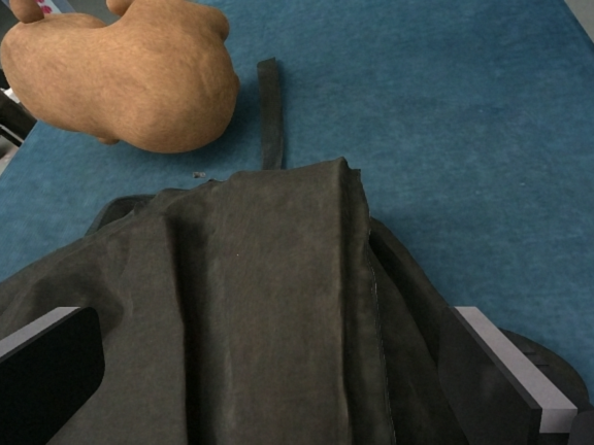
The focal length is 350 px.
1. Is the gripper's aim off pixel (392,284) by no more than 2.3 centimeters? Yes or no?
no
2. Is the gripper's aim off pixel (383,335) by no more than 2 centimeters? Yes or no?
no
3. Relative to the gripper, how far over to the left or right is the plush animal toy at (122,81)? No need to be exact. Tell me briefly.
15 centimeters left.
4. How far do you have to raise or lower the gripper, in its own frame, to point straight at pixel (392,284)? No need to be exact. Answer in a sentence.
Move 2 centimeters down.
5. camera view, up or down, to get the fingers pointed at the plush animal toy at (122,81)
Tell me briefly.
Up, in the camera frame.
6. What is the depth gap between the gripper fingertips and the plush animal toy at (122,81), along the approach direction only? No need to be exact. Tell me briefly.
Approx. 21 centimeters.
